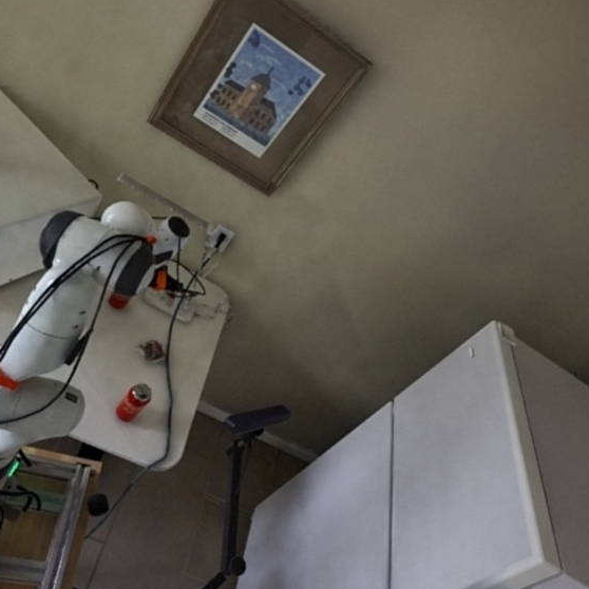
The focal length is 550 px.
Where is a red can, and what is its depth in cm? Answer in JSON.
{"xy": [125, 412], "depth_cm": 155.0}
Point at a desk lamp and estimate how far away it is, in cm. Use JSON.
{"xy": [197, 220], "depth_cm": 175.7}
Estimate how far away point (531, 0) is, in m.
1.533
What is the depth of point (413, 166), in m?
1.848
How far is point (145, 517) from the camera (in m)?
2.183
